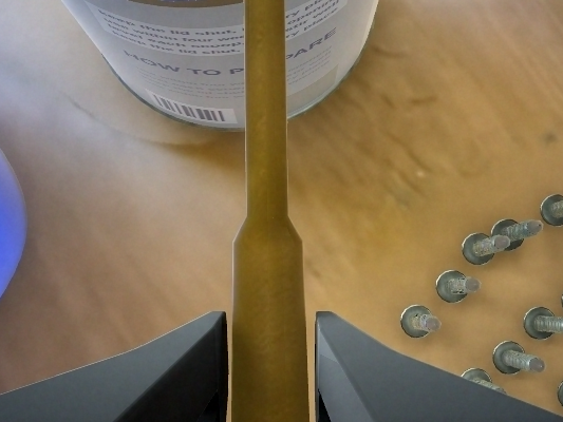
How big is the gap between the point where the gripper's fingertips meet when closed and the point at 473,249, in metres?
0.19

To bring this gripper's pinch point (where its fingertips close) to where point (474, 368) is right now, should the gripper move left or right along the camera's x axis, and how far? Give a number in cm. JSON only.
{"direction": "right", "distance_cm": 8.2}

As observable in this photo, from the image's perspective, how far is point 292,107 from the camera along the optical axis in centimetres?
29.2

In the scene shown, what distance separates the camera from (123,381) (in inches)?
2.57

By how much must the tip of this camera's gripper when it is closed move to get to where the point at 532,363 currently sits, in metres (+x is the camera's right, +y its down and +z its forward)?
(0.094, 0.033, 0.139)

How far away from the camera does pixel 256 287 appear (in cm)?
10.2

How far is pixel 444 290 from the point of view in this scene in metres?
0.29

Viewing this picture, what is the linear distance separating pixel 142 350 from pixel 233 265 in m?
0.03

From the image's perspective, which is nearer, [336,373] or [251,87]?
[336,373]

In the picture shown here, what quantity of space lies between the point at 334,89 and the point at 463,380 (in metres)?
0.25

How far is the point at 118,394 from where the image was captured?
0.199ft

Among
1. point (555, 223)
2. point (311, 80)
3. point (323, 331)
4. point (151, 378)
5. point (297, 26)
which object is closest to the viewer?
point (151, 378)

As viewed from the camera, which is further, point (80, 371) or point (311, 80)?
point (311, 80)

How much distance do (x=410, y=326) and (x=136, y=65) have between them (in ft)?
0.49

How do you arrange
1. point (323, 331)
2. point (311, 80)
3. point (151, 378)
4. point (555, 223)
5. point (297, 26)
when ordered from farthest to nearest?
1. point (555, 223)
2. point (311, 80)
3. point (297, 26)
4. point (323, 331)
5. point (151, 378)

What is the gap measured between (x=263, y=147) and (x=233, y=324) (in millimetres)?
27

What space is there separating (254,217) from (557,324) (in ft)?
0.65

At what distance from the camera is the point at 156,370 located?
70 mm

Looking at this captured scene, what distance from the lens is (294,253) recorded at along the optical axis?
0.340 ft

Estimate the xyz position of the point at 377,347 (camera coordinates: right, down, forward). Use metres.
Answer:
(0.011, 0.016, 0.081)

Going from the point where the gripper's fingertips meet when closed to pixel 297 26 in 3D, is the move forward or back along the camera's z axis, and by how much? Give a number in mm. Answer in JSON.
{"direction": "forward", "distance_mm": 92}

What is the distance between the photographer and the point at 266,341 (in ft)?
0.34

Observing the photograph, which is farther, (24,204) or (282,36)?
(24,204)

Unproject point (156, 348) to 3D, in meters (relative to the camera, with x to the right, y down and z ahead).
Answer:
(-0.014, 0.016, 0.081)

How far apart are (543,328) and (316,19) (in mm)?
157

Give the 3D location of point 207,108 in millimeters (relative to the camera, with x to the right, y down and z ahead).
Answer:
(-29, -40, 274)

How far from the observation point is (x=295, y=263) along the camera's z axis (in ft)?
0.34
